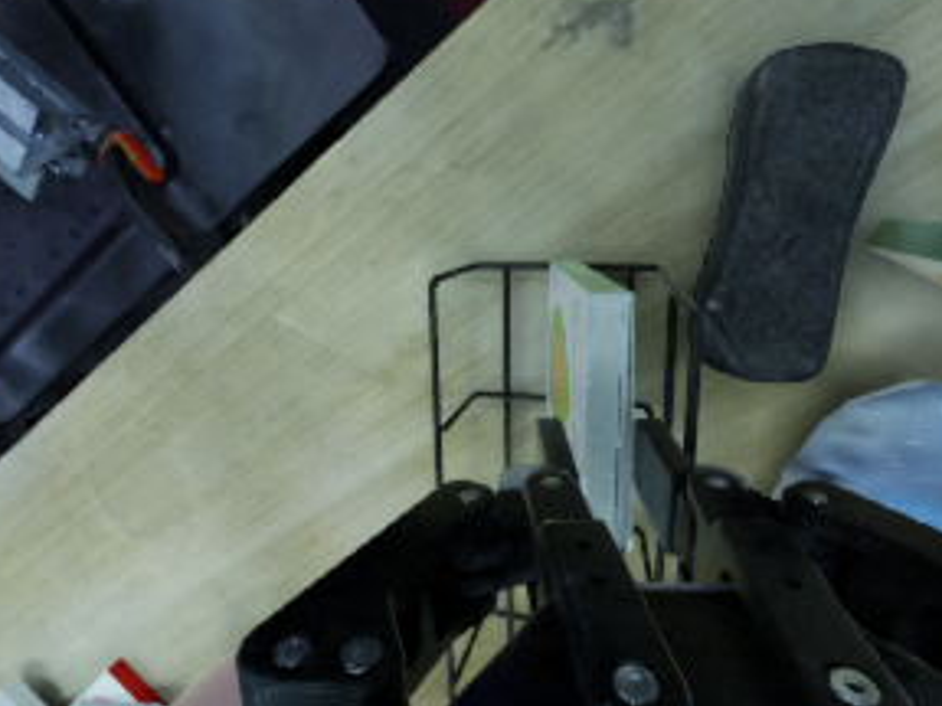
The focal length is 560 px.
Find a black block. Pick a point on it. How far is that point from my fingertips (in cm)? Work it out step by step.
Where the fingertips would meet: at (598, 448), depth ≈ 16.8 cm
Black block: at (776, 214), depth ≈ 21.1 cm
Forward = object depth - fingertip depth = 21.1 - 16.8 = 4.3 cm
Right of the fingertips ≈ 7.7 cm
Down from the fingertips ≈ -8.0 cm
Total distance = √(forward² + right² + down²) = √(4.3² + 7.7² + (-8.0)²) = 11.9 cm
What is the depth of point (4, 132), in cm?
32.1
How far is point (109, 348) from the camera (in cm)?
133.2
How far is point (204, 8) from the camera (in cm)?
33.4
